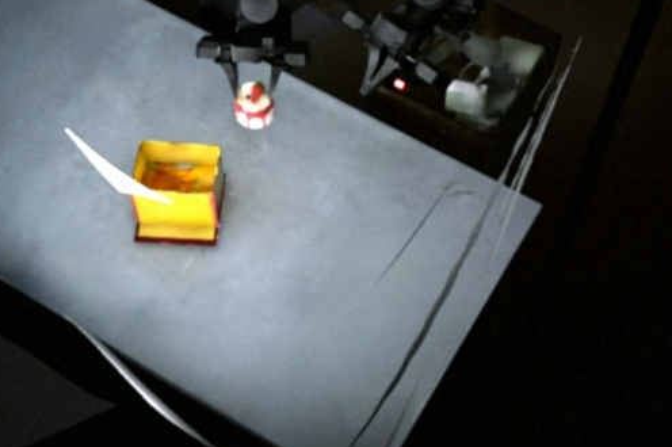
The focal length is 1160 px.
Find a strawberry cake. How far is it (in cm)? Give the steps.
Pixel: (252, 103)
Edges: (251, 82), (257, 128)
Apparent span = sqrt((257 - 251)^2 + (128 - 82)^2) = 46 px
Physical span: about 7.9 cm
Depth = focal length * physical span / apparent span = 1160 * 7.9 / 46 = 199.2 cm
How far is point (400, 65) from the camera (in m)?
1.75
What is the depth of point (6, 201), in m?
1.97
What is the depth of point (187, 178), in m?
1.96
